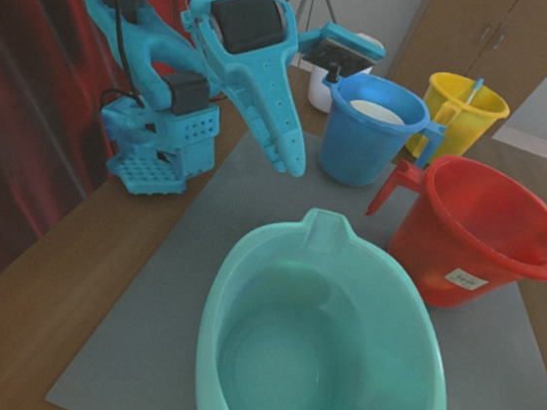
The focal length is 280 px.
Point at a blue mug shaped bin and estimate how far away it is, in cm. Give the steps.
Pixel: (356, 153)
Edge pixels: (324, 127), (442, 132)
Apparent span = √((442 − 324)² + (132 − 127)²) = 118 px
Real span ≈ 14.0 cm
Distance from the camera = focal length × real span ÷ apparent span = 280 × 14.0 ÷ 118 = 33.2 cm
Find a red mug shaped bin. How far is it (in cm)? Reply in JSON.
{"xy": [484, 213], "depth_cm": 30.1}
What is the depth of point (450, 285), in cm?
25.1
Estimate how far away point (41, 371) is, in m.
0.196
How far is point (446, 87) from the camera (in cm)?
48.0
